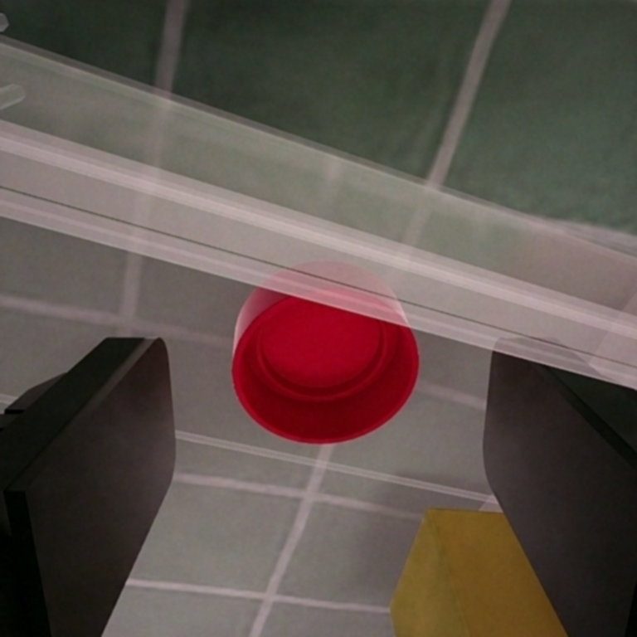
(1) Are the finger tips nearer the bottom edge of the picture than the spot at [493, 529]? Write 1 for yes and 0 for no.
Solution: 0
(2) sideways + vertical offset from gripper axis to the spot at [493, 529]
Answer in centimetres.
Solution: 3.4 right, 4.1 down
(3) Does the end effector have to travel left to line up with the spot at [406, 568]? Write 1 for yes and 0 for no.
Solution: 0
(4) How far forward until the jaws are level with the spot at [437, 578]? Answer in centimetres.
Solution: 2.0
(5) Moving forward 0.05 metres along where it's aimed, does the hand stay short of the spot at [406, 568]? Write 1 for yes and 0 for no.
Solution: 0
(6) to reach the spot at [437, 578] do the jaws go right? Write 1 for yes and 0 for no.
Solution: 1
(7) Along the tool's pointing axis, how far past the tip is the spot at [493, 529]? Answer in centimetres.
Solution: 2.9
